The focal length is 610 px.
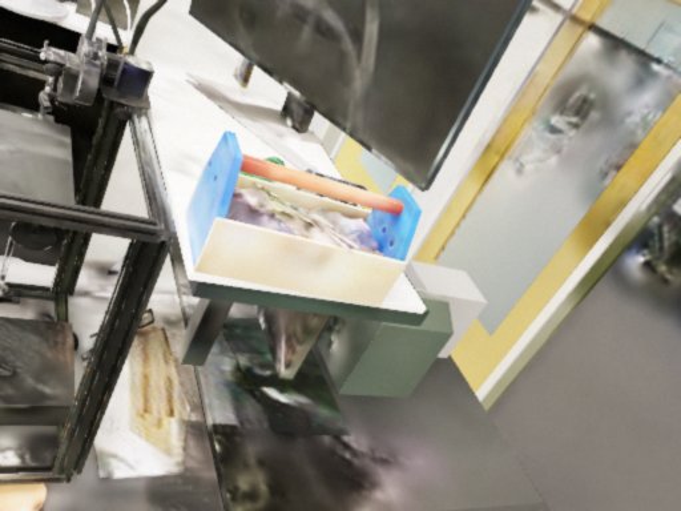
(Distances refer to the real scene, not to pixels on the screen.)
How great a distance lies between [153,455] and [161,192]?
19.46 inches

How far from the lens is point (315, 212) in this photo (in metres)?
0.759

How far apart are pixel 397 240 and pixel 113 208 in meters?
1.019

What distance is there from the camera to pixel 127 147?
5.965ft

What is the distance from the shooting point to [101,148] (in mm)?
1013

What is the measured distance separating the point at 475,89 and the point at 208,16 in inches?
22.64

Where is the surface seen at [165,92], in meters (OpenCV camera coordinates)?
(-0.291, -0.271, 1.017)

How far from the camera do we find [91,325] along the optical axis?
3.886ft

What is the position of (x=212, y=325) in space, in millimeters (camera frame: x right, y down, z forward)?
(-246, 134, 1170)

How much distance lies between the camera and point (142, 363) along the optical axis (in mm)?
1158

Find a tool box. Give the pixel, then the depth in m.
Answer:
(358, 258), 0.709 m

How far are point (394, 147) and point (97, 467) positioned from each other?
684mm

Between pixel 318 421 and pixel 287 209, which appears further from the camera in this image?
pixel 318 421

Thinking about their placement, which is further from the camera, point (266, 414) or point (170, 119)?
point (266, 414)

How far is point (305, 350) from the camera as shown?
0.888m

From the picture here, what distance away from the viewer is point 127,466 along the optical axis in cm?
97.1

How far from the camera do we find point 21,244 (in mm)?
715
